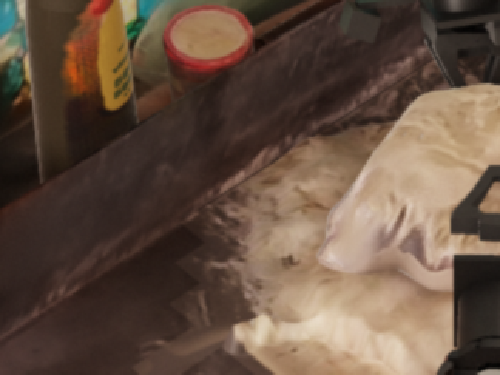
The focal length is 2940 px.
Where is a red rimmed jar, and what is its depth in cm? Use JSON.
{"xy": [218, 30], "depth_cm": 239.8}
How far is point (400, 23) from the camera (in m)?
2.505
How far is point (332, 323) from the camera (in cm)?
230.9
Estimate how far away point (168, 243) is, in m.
2.402
